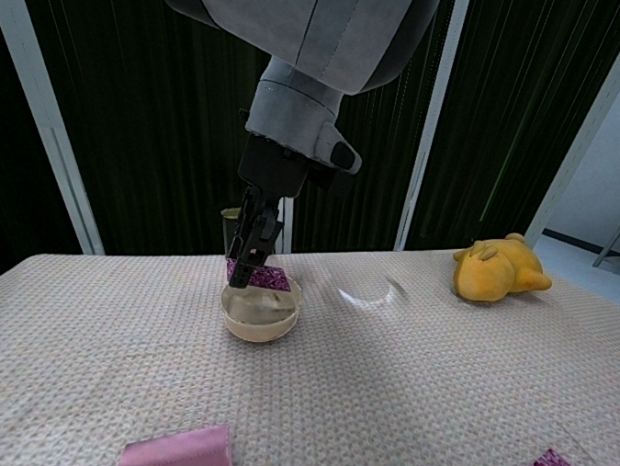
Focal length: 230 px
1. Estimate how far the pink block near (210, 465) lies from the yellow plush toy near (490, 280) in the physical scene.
The vector from the yellow plush toy near (490, 280) to the pink block near (210, 465) has a length of 46.9 cm.
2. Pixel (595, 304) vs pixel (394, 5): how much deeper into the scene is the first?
How much farther pixel (595, 304) is than pixel (394, 5) from the camera: 37.2 cm.
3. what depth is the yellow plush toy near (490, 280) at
The camera sees the yellow plush toy near (490, 280) at a depth of 41.4 cm.
